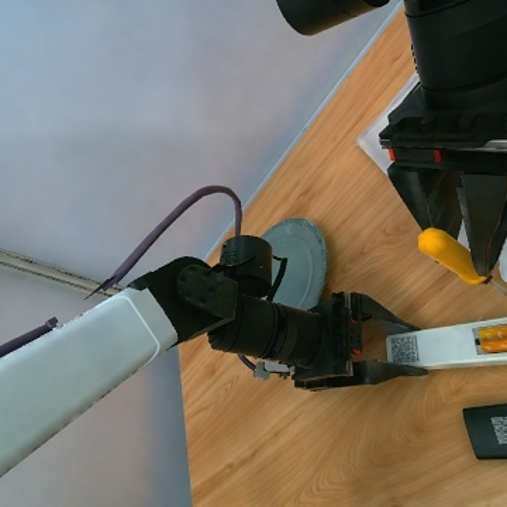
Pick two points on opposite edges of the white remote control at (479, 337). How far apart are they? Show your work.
Actual size ~ 3.9 cm
Edges: (478, 321), (481, 366)
Size in the image = sqrt((481 - 478)**2 + (366 - 321)**2) = 45 px
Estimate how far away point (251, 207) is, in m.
0.776
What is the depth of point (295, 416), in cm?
47.3
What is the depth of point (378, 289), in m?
0.441
